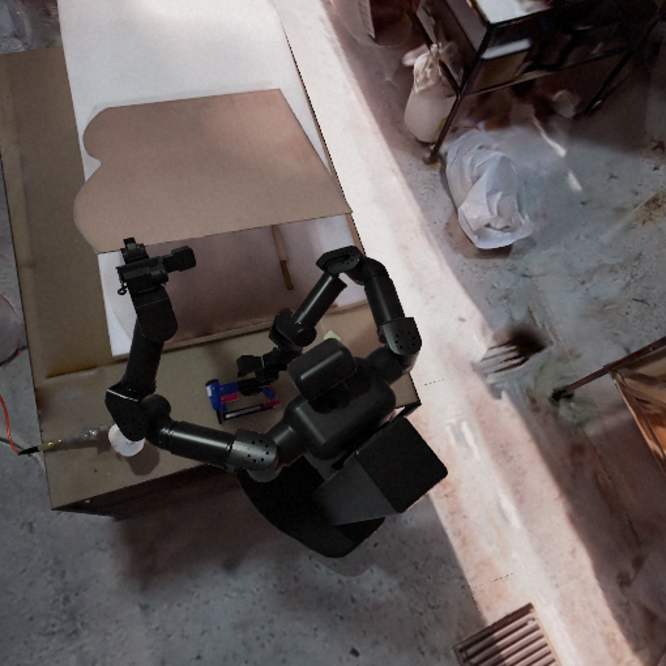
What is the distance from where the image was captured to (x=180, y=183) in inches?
65.29

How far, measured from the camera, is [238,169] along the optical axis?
5.649 ft

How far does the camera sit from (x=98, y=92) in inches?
84.10

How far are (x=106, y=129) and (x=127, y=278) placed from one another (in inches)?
41.37

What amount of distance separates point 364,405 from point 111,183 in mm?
1041

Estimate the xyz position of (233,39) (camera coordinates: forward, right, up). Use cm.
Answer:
(229.5, -41.9, 123.0)

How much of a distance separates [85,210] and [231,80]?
3.312 feet

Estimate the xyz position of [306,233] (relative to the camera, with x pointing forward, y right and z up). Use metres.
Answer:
(2.026, -0.099, 0.370)

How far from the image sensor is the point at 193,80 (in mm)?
2209

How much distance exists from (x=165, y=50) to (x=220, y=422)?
1.550 metres

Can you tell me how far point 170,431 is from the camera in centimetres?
131.0

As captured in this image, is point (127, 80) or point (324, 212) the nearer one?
point (324, 212)

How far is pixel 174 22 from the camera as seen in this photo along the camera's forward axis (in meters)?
2.293

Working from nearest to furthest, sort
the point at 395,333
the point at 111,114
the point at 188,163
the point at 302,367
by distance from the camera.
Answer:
the point at 302,367
the point at 395,333
the point at 188,163
the point at 111,114

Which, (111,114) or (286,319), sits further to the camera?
(111,114)

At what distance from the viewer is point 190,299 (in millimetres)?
1884

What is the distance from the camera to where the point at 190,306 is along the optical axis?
1875 millimetres
